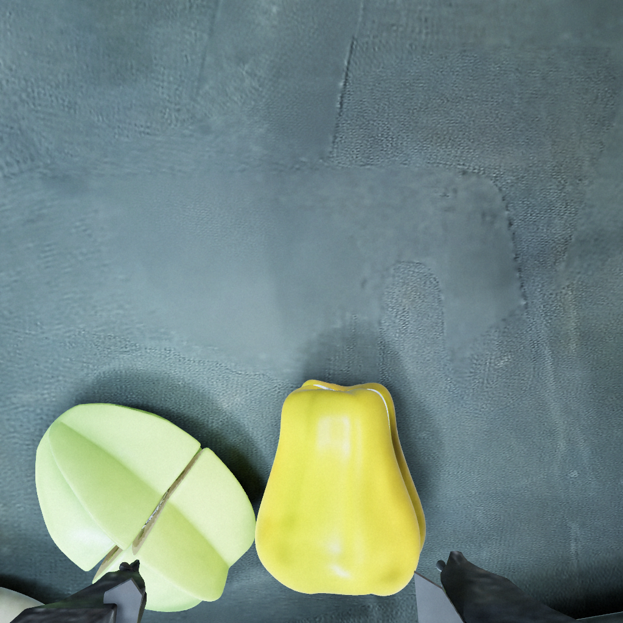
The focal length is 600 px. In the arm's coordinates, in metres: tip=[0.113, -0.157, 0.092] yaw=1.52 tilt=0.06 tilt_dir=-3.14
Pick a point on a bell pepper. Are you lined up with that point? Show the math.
Bell pepper: pixel (347, 505)
Spot straight below the gripper: (301, 455)
Gap right in the picture ≈ 0.013 m
Gap up in the picture ≈ -0.009 m
Picture right, in the arm's axes = (cos(yaw), sin(yaw)) = (cos(1.52), sin(1.52)) = (0.051, 0.999)
Picture up, in the arm's axes = (-sin(yaw), cos(yaw)) = (-0.999, 0.051)
Move = gap right × picture right + gap up × picture up = 0.013 × (0.051, 0.999) + (-0.009) × (-0.999, 0.051) = (0.010, 0.013) m
New position = tip + move = (0.113, -0.157) + (0.010, 0.013) = (0.123, -0.144) m
Length of the move = √(0.010² + 0.013²) = 0.016 m
Lined up (within 0.02 m)? 0.016 < 0.02, so yes
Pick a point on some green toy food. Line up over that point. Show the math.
Green toy food: pixel (112, 460)
Spot straight below the gripper: (301, 455)
Gap right in the picture ≈ -0.056 m
Gap up in the picture ≈ -0.005 m
Picture right, in the arm's axes = (cos(yaw), sin(yaw)) = (cos(1.52), sin(1.52)) = (0.051, 0.999)
Picture up, in the arm's axes = (-sin(yaw), cos(yaw)) = (-0.999, 0.051)
Move = gap right × picture right + gap up × picture up = -0.056 × (0.051, 0.999) + (-0.005) × (-0.999, 0.051) = (0.002, -0.056) m
New position = tip + move = (0.113, -0.157) + (0.002, -0.056) = (0.115, -0.213) m
Length of the move = √(0.002² + (-0.056)²) = 0.056 m
Already lined up (within 0.02 m)? 0.056 ≥ 0.02, so no
